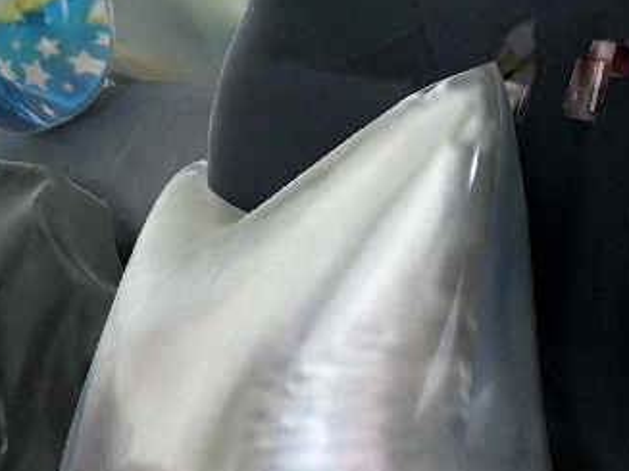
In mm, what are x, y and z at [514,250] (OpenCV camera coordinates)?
(30, 2, 169)

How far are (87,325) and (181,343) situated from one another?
0.225 meters

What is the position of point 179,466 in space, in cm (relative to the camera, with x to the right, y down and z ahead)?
(-2.3, 3.9, 18.6)

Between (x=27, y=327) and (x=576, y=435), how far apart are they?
0.279 meters

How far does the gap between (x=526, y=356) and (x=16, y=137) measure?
661 mm

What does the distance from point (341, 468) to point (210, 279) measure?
0.144ft

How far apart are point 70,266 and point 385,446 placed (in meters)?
0.286

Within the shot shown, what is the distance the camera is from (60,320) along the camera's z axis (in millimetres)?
418

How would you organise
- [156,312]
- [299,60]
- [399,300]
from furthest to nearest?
1. [299,60]
2. [156,312]
3. [399,300]

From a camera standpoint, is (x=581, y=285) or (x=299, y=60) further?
(x=299, y=60)

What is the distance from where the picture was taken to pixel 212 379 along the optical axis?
0.186 m

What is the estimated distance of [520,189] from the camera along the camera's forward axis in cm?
17.0

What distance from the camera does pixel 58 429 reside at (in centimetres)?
38.7

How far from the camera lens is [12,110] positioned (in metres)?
0.689

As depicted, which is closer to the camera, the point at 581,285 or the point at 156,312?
the point at 581,285

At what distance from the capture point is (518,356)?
6.80 inches

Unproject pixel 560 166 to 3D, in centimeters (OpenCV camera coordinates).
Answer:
(4.1, -1.1, 18.5)

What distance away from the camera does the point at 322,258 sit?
0.175 m

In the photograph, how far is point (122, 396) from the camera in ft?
0.680

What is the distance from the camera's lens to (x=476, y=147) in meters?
0.164

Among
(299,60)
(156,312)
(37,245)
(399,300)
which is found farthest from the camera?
(37,245)

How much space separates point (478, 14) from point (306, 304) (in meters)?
0.067
